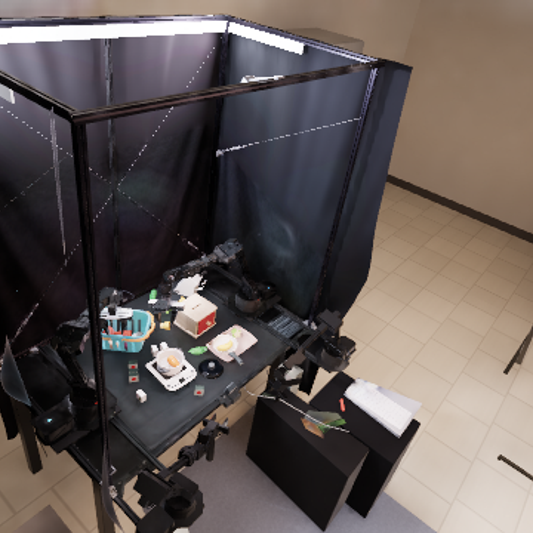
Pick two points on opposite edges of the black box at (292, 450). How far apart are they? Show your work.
Actual size ≈ 56.6 cm
Endpoints: (253, 421), (349, 492)
Apparent size = √((349 − 253)² + (492 − 421)²) = 119 px
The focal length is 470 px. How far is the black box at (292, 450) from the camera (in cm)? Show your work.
Distance = focal length × actual size ÷ apparent size = 470 × 56.6 ÷ 119 = 223.5 cm
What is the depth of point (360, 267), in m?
2.168
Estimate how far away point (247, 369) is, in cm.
211.8
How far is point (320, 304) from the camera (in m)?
2.333
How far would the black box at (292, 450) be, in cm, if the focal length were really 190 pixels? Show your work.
Distance = focal length × actual size ÷ apparent size = 190 × 56.6 ÷ 119 = 90.4 cm
